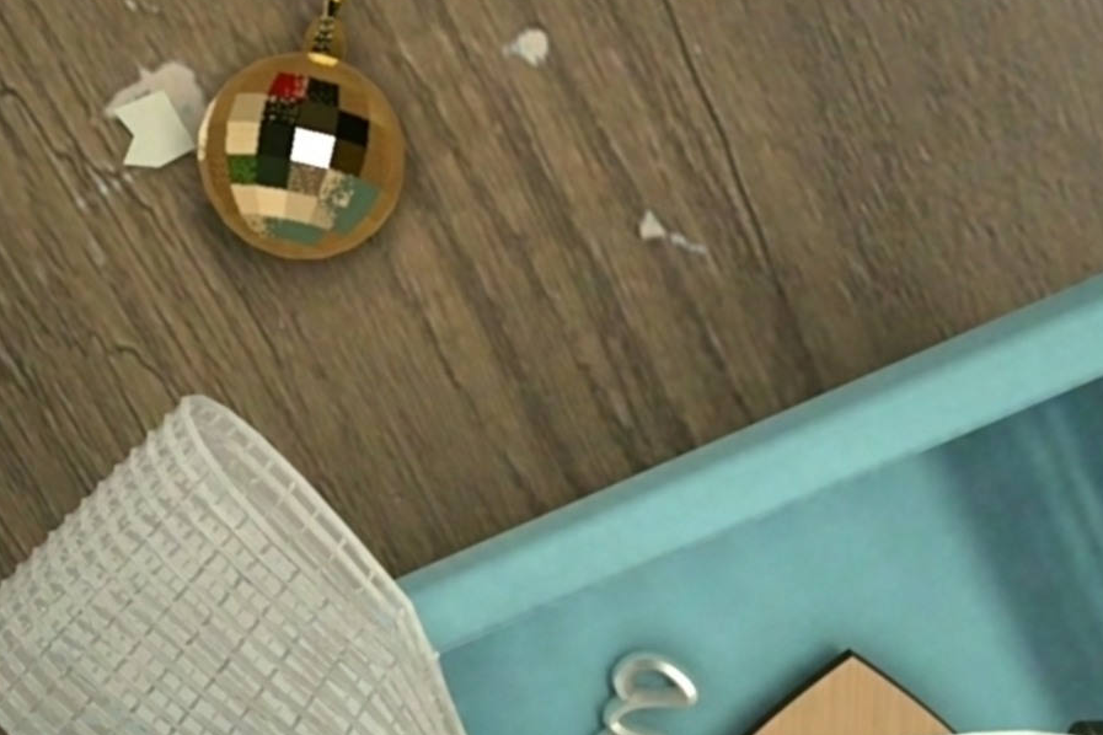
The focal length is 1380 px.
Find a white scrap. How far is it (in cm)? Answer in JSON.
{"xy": [155, 127], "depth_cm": 21.9}
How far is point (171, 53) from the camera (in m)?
0.218
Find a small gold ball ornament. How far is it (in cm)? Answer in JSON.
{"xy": [280, 143], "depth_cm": 19.2}
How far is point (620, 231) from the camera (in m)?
0.220
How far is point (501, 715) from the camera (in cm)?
24.1
